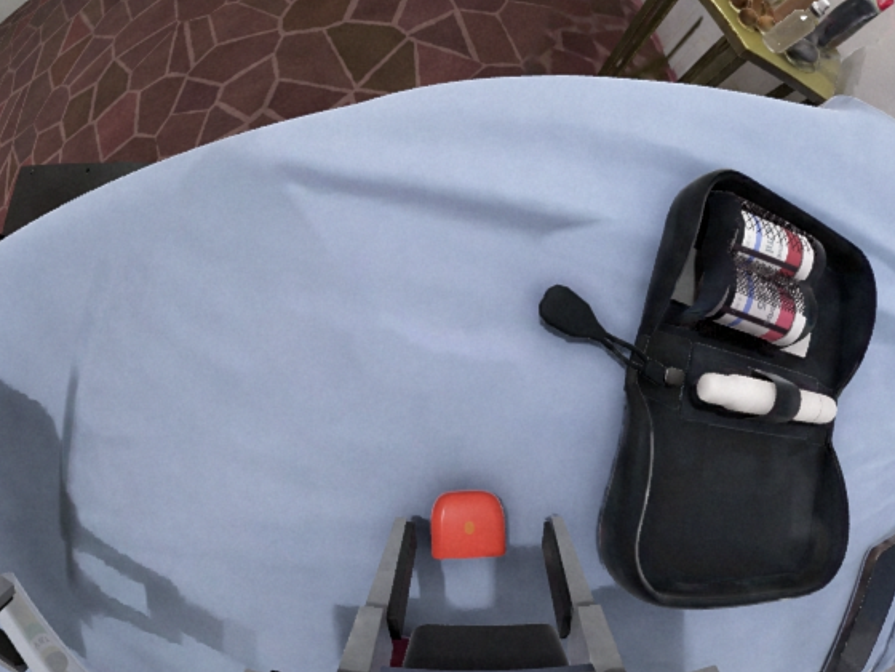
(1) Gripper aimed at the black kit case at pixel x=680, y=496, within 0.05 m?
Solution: Nope
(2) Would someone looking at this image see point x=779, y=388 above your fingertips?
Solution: Yep.
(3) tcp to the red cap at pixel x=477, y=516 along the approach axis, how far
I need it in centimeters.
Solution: The red cap at pixel x=477, y=516 is 0.5 cm ahead.
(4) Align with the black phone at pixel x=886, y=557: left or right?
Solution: Pretty sure it's right.
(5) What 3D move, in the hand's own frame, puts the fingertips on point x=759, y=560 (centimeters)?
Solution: Move the gripper 14.5 cm to the right, 4.7 cm down and 0.6 cm forward.
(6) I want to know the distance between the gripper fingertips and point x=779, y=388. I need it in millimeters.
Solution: Around 142 mm to point x=779, y=388.
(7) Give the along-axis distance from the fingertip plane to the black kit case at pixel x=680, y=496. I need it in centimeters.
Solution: 1.8 cm from the fingertips.
